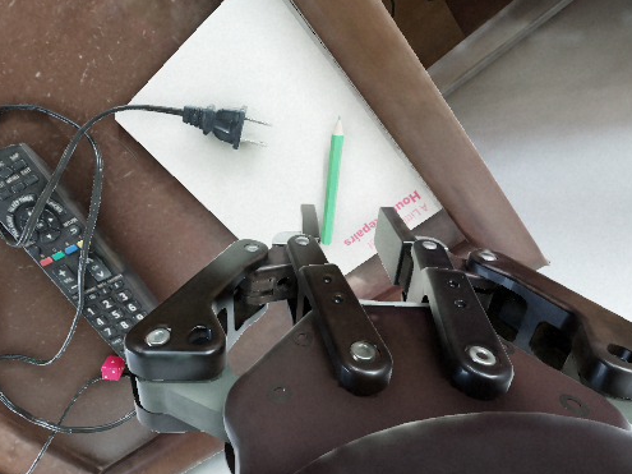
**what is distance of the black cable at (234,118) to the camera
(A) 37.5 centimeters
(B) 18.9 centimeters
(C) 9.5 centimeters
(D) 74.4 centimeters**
B

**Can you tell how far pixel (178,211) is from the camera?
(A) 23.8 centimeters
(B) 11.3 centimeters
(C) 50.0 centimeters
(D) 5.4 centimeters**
A

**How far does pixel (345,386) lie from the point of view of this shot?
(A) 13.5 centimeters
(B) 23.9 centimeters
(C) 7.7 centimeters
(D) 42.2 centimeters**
C

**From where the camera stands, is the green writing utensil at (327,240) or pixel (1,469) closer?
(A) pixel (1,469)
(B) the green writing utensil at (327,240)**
B

